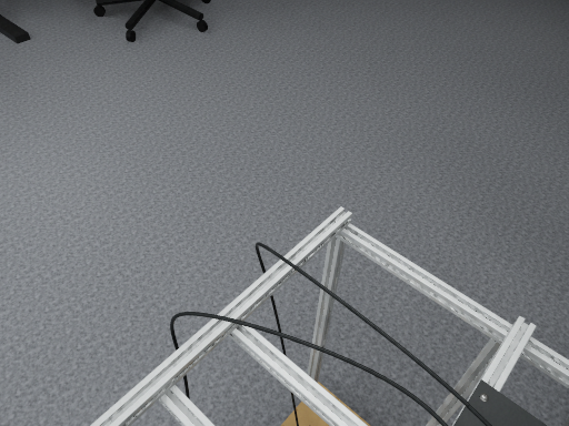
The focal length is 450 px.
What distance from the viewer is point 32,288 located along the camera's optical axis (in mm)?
1275

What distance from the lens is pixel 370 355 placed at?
1.169m

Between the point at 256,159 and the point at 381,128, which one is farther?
the point at 381,128

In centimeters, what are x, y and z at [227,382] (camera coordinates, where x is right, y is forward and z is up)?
(-14.0, 111.0, -41.4)

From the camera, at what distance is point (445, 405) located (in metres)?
0.692

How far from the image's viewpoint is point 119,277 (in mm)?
1310

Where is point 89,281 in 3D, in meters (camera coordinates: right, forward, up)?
(-0.557, 1.299, -0.195)

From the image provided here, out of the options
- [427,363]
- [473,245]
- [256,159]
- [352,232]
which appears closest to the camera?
[352,232]

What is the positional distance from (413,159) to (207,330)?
139.1cm

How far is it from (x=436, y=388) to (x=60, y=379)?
0.915 meters

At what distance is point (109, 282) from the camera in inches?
51.11

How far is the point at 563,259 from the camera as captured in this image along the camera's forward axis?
4.620 ft

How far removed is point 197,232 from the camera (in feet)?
4.714

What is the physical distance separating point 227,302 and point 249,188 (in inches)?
18.30

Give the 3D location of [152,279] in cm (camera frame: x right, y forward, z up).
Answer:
(-38.0, 131.1, -19.1)

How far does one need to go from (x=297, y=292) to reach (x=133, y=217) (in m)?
0.591

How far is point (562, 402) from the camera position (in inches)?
43.37

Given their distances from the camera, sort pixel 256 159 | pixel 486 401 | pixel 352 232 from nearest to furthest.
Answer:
pixel 486 401, pixel 352 232, pixel 256 159

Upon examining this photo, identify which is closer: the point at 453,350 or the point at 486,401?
the point at 486,401

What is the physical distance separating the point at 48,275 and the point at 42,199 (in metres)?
0.334

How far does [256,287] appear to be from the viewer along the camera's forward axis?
539 mm

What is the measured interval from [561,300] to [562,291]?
0.113 feet

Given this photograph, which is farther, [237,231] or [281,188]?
[281,188]
